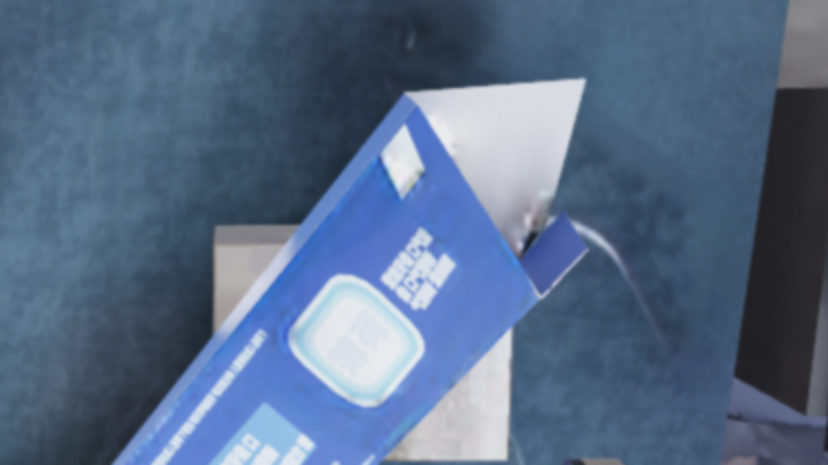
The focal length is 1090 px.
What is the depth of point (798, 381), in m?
0.481
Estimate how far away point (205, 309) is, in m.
0.449
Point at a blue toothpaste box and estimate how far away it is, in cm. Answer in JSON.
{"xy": [296, 434], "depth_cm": 35.0}
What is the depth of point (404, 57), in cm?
43.3
